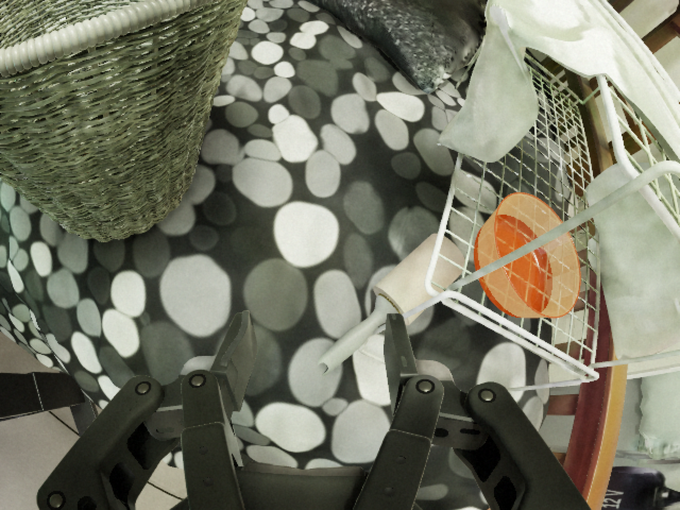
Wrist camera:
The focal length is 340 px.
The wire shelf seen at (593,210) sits 129 mm from the camera.
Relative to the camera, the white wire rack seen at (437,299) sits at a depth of 261 mm.
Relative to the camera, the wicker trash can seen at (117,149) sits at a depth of 173 mm.
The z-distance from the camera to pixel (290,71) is 493 mm.
